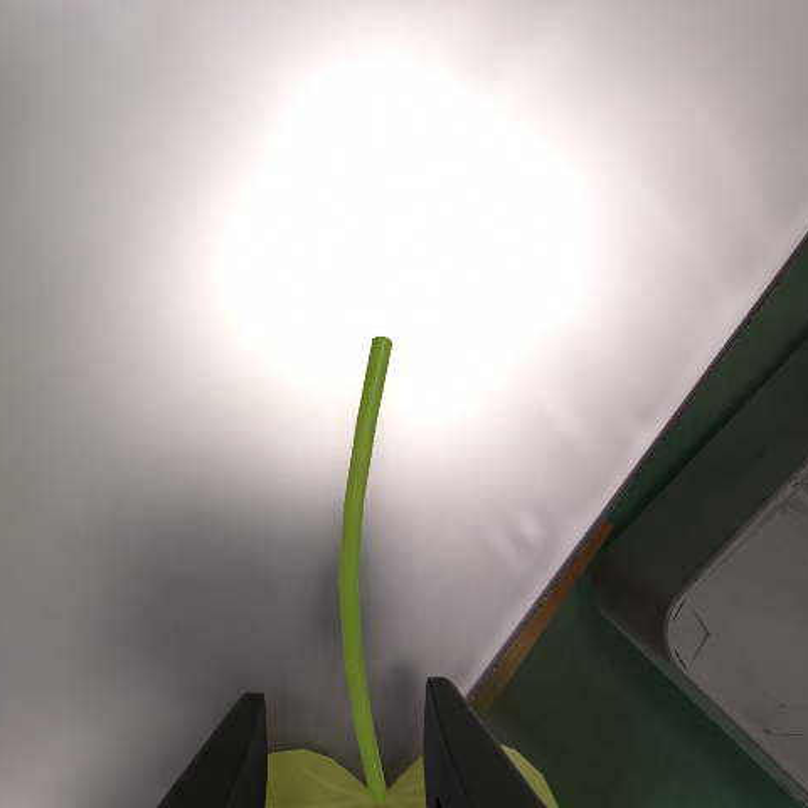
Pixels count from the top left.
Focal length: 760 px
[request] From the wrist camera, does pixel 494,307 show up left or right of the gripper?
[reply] right
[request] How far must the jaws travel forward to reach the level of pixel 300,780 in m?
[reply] 0.006 metres
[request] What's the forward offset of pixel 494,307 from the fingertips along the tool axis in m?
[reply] 0.044 metres
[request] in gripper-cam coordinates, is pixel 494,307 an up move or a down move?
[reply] up
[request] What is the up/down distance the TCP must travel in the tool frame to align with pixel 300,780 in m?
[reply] 0.019 metres down
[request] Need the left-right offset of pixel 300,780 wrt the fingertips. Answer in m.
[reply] 0.007 metres left
